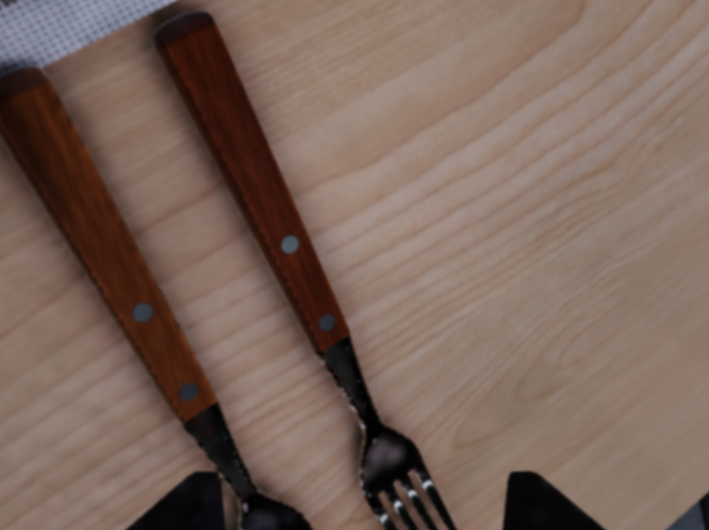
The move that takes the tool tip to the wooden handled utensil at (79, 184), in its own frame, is 0.06 meters left, 0.01 meters up and 0.10 meters forward.
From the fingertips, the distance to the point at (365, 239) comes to 0.14 meters.
